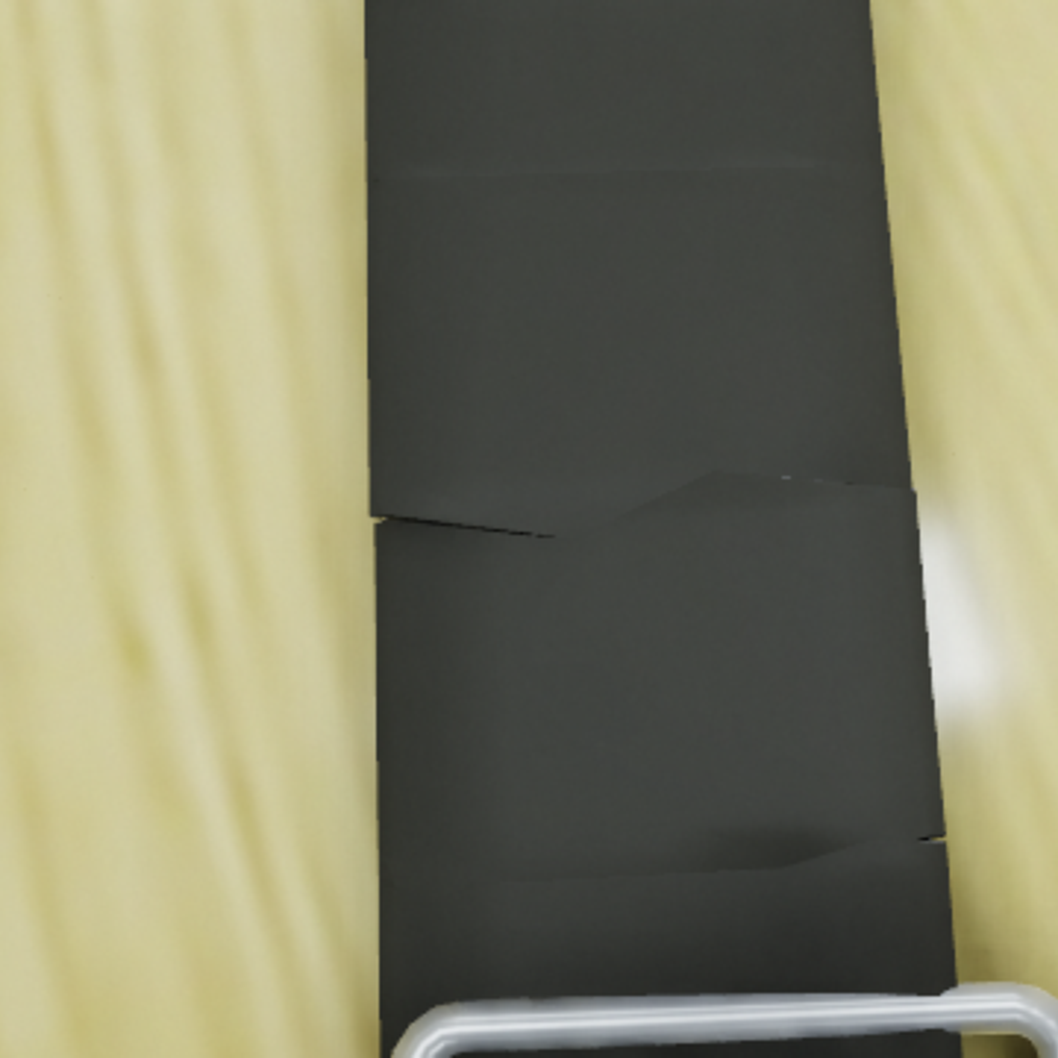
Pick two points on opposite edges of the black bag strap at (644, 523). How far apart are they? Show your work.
Actual size ≈ 3.7 cm
Edge pixels: (373, 529), (919, 517)
Size in the image = √((919 - 373)² + (529 - 517)²) = 546 px
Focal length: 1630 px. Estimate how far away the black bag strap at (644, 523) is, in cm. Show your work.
Distance = focal length × actual size / size in the image = 1630 × 3.7 / 546 = 11.0 cm
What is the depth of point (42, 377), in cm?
12.3
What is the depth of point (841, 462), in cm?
11.3
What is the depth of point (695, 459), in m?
0.113
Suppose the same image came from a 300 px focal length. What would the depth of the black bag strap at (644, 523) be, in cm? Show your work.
Distance = focal length × actual size / size in the image = 300 × 3.7 / 546 = 2.0 cm
